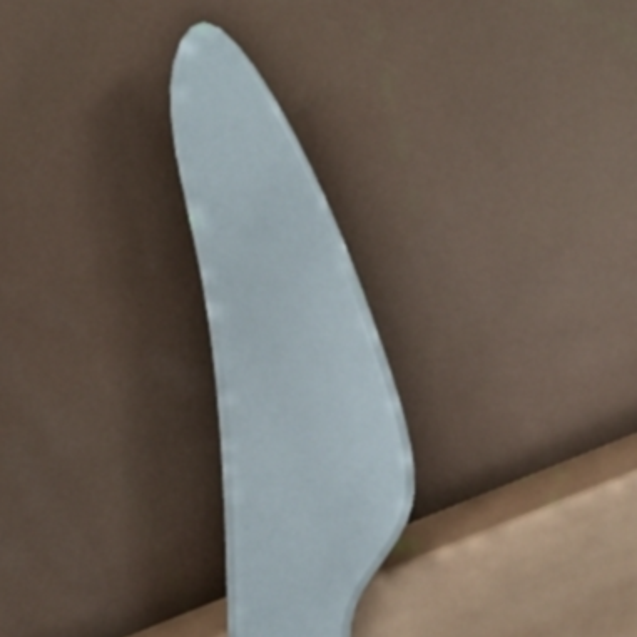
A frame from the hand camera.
### I'd like to know the distance between the surface at <472, 69> and the grey knife at <320, 555>. In cm, please. Leave out the unit.
7.5

### Could you estimate how far the grey knife at <320, 555> is from the camera? In cm, please. Leave out the unit.
16.6

### In three-dimensional space, how far apart are the surface at <437, 589> and the surface at <428, 181>? In cm, please. Leave out the unit.
6.0

### Give me the depth of the surface at <520, 248>. In cm, please. Leave out the unit.
17.7

### The surface at <437, 589> is how far from the camera? In cm, please. Leave out the unit.
17.1

### From this vantage point, how far off is the surface at <472, 69>? In cm, please. Leave out the unit.
17.2

